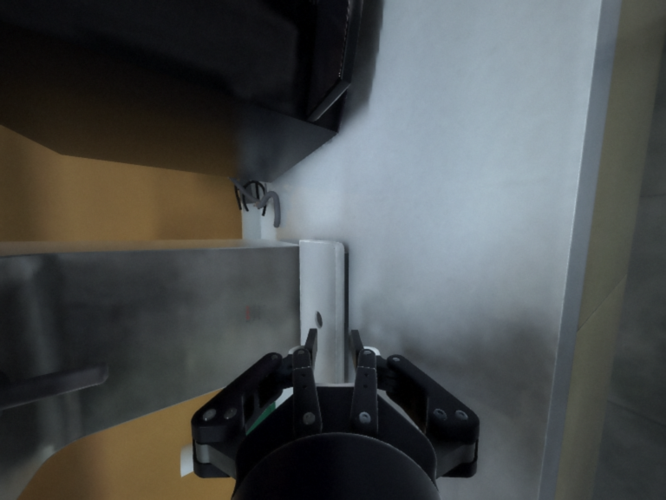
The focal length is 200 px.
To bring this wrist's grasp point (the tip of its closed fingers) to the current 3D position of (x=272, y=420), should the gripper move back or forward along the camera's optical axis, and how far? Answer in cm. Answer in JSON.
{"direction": "back", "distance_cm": 9.8}

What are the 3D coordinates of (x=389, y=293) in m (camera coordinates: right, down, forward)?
(0.048, 0.037, 0.170)

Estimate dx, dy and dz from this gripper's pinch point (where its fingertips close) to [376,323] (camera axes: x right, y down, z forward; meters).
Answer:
(0.040, -0.017, -0.005)

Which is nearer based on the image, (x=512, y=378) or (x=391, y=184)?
(x=512, y=378)

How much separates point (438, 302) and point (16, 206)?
0.724m

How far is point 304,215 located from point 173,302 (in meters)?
0.196

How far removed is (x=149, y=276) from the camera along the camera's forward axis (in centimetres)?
19.8

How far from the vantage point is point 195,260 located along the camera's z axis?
0.712ft

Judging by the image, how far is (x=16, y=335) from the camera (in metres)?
0.150

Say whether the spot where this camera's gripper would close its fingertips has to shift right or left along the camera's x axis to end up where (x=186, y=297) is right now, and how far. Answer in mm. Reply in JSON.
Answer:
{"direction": "left", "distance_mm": 159}

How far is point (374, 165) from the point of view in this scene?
0.589 ft

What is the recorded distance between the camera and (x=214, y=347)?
0.773ft

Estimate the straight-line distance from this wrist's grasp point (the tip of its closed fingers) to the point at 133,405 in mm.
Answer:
216

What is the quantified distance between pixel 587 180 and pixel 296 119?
0.207 m

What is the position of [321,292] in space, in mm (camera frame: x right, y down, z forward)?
(-13, 49, 227)

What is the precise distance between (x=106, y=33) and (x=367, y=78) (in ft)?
0.598

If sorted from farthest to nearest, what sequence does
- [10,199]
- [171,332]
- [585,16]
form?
[10,199]
[171,332]
[585,16]

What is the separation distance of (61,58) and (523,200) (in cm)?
28.8

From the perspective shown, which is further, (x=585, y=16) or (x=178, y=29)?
(x=178, y=29)

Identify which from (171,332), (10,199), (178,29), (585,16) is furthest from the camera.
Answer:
(10,199)

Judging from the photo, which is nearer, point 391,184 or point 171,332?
point 391,184

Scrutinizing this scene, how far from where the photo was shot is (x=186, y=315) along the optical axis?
0.714ft

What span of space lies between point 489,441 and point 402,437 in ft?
0.228

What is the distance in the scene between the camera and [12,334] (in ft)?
0.483

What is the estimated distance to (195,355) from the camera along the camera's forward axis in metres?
0.226

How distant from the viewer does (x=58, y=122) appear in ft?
0.686

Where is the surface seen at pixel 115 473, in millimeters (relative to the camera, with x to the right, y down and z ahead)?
(-531, 545, 487)
